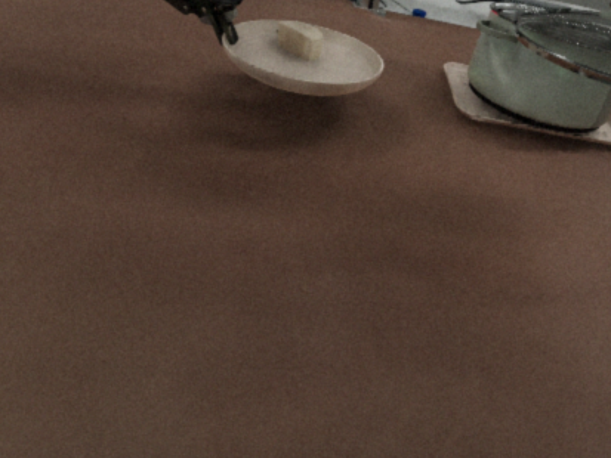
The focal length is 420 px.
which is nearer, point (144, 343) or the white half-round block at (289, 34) Point (144, 343).
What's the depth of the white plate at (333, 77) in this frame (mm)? Approximately 524 millimeters.
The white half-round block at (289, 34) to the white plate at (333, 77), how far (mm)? Approximately 88 millimeters.
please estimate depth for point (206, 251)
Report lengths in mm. Approximately 380 millimeters.
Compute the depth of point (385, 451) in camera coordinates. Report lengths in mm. Approximately 275 millimeters.
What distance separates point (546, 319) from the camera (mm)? Approximately 345 millimeters.
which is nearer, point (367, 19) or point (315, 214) Point (315, 214).
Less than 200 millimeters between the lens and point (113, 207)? No.
